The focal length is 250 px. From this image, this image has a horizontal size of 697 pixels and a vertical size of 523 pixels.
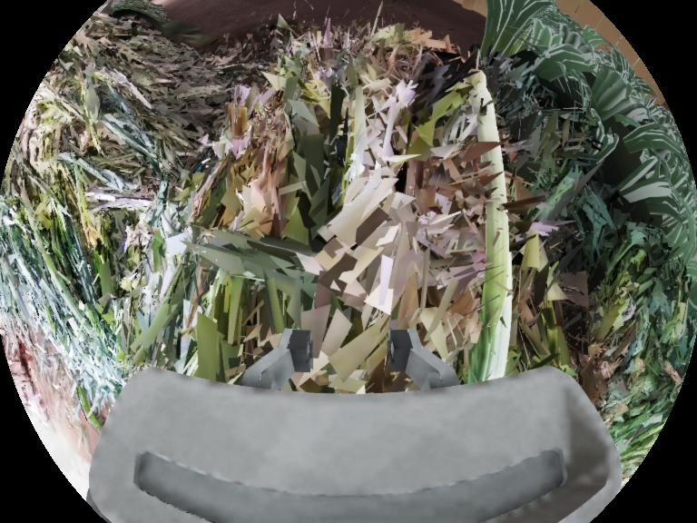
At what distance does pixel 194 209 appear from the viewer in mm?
246

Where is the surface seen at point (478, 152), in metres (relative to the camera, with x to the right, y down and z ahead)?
(0.110, -0.092, 0.174)

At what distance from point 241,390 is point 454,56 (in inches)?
12.54

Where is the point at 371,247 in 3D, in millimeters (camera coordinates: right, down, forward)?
(16, -10, 171)

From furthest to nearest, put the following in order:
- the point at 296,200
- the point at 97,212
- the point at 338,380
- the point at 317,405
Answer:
the point at 97,212
the point at 296,200
the point at 338,380
the point at 317,405

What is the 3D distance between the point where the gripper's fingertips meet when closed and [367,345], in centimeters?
6.2

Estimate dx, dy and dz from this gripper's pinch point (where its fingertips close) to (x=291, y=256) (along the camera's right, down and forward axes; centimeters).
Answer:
(-4.7, -4.6, 6.4)

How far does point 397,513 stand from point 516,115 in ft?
1.28

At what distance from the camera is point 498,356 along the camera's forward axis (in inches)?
7.12

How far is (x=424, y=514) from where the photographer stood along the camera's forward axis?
39 mm

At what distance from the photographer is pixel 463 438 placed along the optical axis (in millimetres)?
58

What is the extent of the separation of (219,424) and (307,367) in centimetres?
5.9

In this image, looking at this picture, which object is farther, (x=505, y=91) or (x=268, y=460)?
(x=505, y=91)

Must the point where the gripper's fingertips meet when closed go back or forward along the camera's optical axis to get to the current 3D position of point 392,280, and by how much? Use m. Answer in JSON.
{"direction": "forward", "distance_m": 0.045}

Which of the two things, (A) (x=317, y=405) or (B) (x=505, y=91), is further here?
(B) (x=505, y=91)

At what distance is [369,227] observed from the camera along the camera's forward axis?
0.15 metres

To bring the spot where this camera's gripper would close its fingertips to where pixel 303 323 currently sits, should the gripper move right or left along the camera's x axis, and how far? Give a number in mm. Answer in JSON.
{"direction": "left", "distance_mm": 30}

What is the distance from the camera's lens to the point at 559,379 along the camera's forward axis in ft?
0.23

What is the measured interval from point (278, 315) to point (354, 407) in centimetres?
10.8

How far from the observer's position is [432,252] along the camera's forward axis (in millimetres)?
201

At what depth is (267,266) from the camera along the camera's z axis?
0.22 meters

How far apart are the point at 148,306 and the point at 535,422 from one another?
0.44 m

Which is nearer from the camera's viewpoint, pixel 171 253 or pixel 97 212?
pixel 171 253

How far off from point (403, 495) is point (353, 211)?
0.14 meters

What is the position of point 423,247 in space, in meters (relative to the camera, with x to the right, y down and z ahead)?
(0.063, -0.012, 0.200)

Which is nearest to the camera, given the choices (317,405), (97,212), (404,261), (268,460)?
(268,460)

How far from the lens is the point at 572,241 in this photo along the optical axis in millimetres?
298
